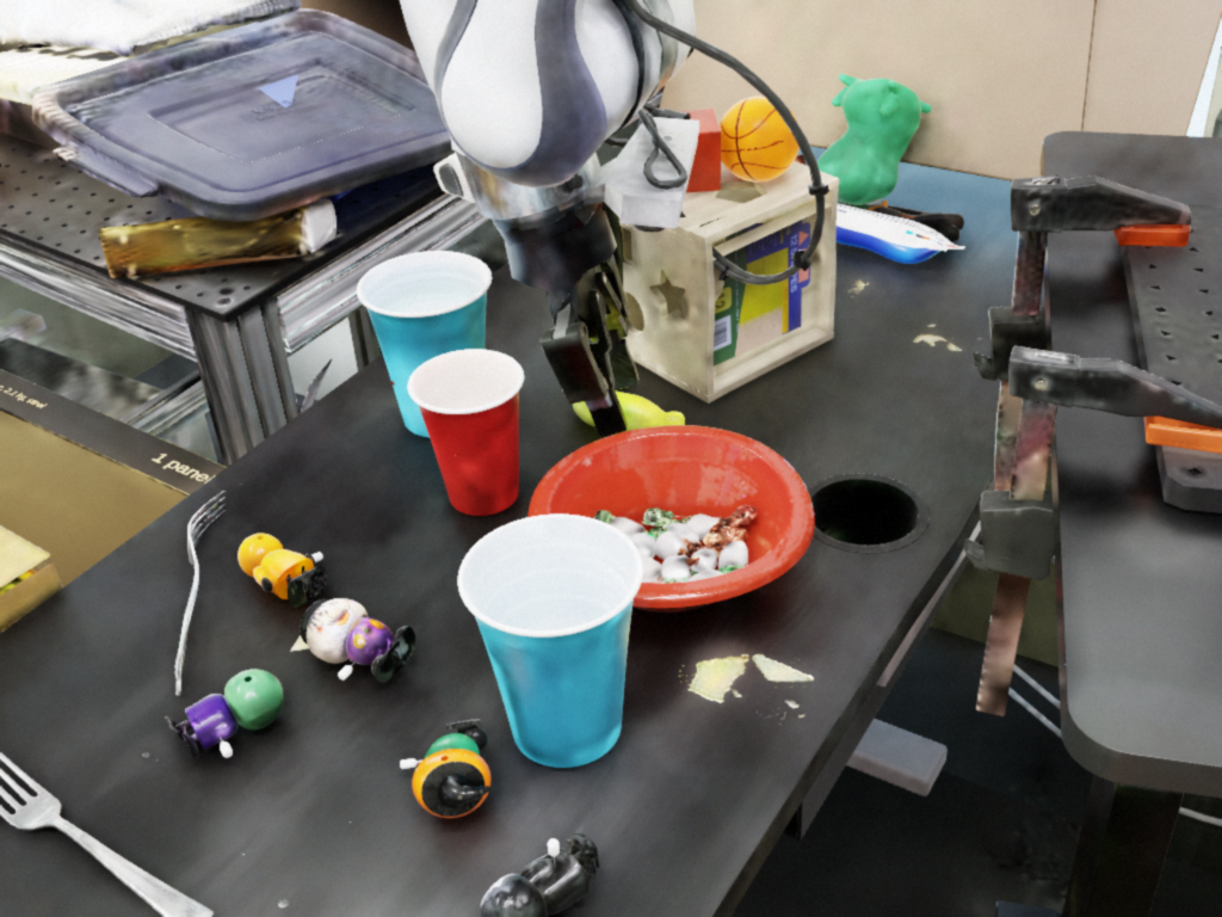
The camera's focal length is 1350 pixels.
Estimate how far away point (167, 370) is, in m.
2.553
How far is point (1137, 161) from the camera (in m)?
0.919
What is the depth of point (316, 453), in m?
1.008
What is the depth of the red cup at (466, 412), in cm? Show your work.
Real size: about 11.3 cm
Edges: (466, 350), (466, 514)
Size in the image = 514 - 350 = 164 px
Distance from the camera = focal length * real size / size in the image = 1350 * 11.3 / 164 = 93.0 cm
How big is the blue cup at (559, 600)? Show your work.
Real size: about 13.5 cm
Edges: (528, 517), (613, 745)
Size in the image = sqrt((613 - 528)^2 + (745 - 517)^2) = 243 px
